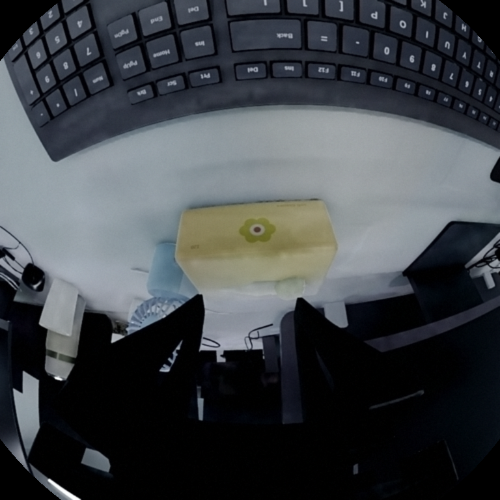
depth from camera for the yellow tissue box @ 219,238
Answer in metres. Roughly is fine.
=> The yellow tissue box @ 219,238 is at a depth of 0.16 metres.
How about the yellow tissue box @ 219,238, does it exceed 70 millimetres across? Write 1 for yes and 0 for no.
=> 1
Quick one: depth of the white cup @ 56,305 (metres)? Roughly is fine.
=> The estimated depth of the white cup @ 56,305 from the camera is 0.28 metres.
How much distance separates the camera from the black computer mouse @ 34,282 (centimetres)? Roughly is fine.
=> In this image, the depth of the black computer mouse @ 34,282 is roughly 27 centimetres.
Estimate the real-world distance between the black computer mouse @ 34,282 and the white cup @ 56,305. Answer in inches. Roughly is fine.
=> The real-world distance between the black computer mouse @ 34,282 and the white cup @ 56,305 is approximately 3 inches.
